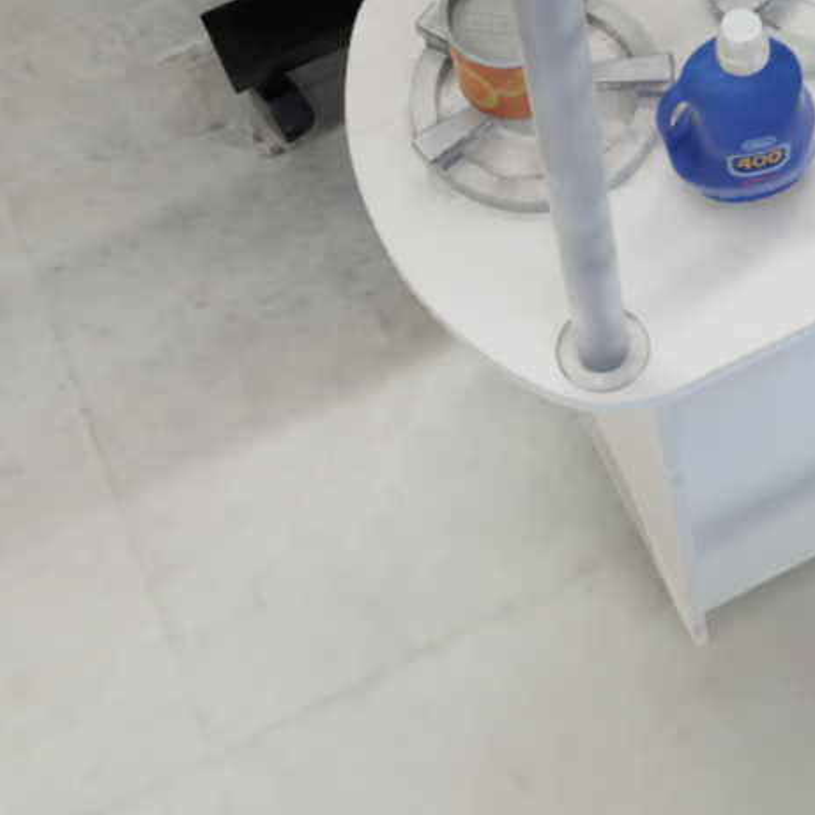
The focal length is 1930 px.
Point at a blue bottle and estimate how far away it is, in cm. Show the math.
Location: (759, 145)
Edge pixels: (664, 146), (809, 91)
Span in the image = √((809 - 664)² + (146 - 91)²) = 155 px
Physical span ≈ 7.4 cm
Depth = focal length · physical span / span in the image = 1930 · 7.4 / 155 = 92.1 cm
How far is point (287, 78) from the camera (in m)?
1.475
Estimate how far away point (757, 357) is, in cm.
92.9
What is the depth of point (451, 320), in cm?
93.9
